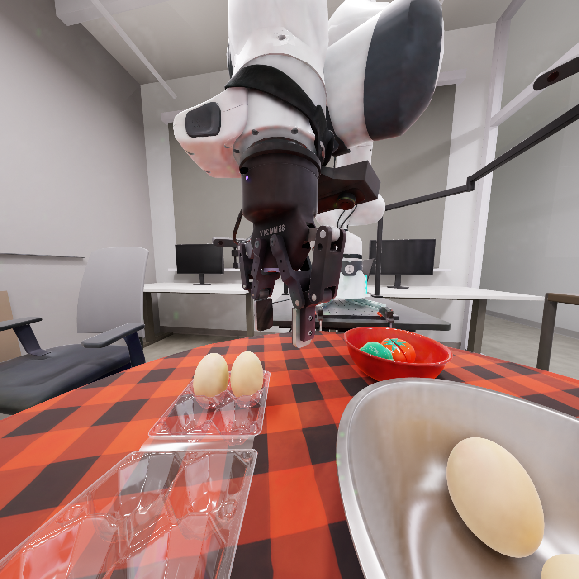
What is the Euclidean distance between the egg located at 243,381 and the surface at 358,48? -> approximately 36.0 centimeters
Is the surface at 358,48 further away from the camera than the surface at 392,367? Return a boolean. -> false
Estimate the real-world distance between the surface at 316,464 and the surface at 392,367. -> approximately 15.7 centimeters
checking depth order, the surface at 316,464 or the surface at 294,397 nearer the camera? -> the surface at 316,464
Is it the surface at 18,506 or the surface at 109,312 that's closer to the camera? -> the surface at 18,506
distance from camera to the egg located at 243,381? -> approximately 22.4 centimeters
What's the distance to the surface at 70,471 from the camera position? -> approximately 16.4 centimeters
